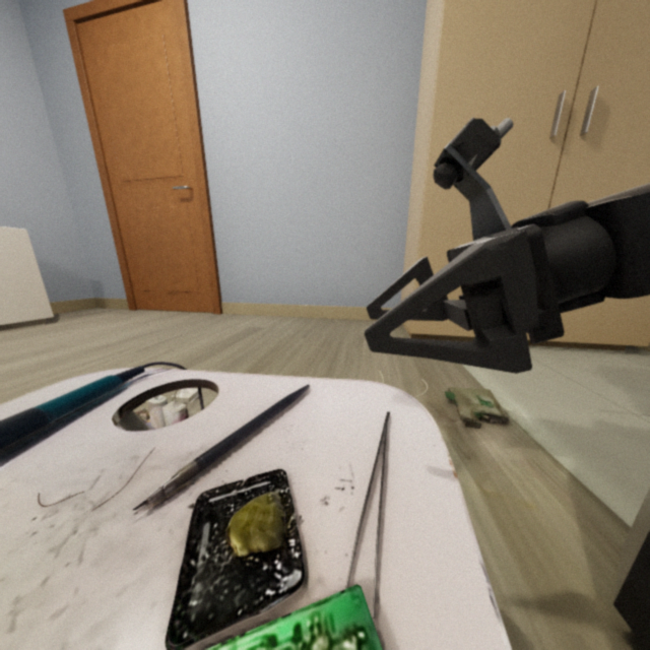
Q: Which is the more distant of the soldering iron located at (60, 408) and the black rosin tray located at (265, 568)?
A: soldering iron
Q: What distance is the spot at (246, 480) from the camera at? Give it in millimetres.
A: 129
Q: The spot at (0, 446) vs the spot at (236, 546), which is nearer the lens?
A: spot at (236, 546)
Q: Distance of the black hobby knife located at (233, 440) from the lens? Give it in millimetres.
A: 155
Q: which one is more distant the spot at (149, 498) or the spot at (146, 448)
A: spot at (146, 448)
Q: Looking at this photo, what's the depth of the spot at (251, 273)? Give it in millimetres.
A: 1759
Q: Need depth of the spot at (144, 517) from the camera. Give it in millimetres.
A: 114
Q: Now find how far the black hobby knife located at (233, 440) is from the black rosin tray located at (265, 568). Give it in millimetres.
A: 78
